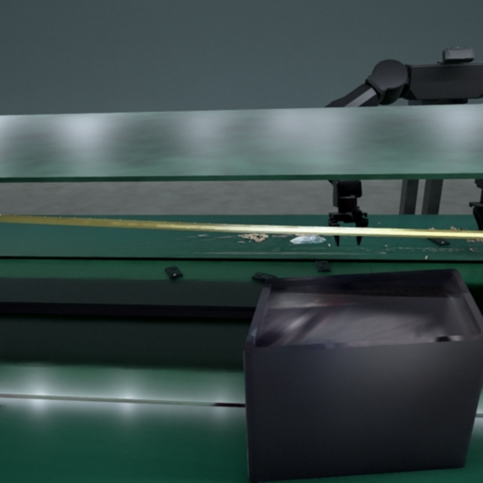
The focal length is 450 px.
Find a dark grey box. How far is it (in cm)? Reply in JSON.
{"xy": [336, 365], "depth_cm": 61.6}
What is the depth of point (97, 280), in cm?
136.0
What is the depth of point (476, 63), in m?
1.521
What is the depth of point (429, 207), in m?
1.856
